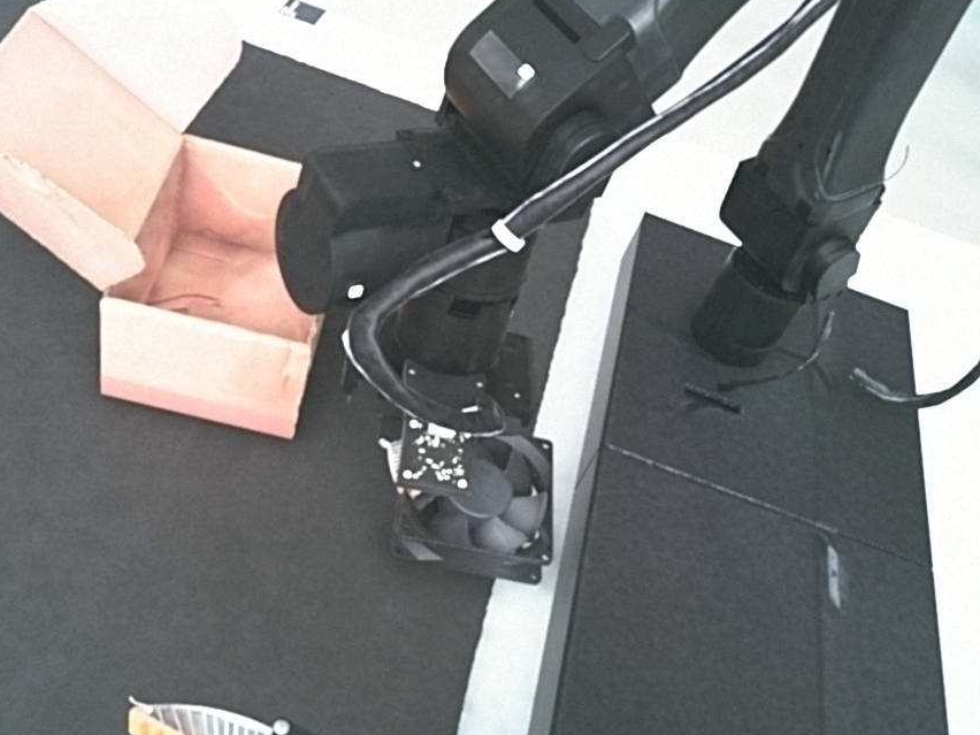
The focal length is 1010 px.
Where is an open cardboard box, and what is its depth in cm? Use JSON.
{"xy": [213, 330], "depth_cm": 58.8}
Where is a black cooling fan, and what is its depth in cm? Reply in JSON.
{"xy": [497, 503], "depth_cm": 60.3}
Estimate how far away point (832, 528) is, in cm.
64.9
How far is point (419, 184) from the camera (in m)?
0.433
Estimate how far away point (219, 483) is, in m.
0.619
